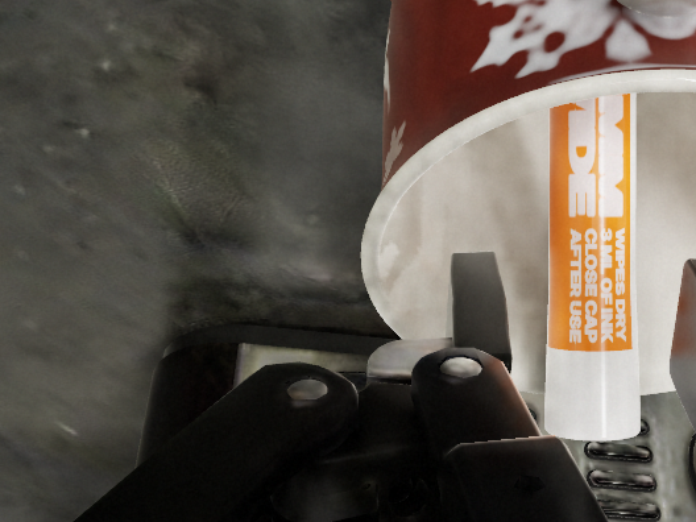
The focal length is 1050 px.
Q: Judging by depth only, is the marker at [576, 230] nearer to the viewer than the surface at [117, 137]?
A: Yes.
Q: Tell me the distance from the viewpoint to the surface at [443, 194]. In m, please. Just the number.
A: 0.228
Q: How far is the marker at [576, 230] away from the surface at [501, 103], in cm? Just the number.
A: 5.3
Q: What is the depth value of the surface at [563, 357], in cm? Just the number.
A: 20.1
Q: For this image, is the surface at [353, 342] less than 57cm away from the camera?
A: Yes.
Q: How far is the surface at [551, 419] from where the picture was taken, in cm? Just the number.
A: 20.4
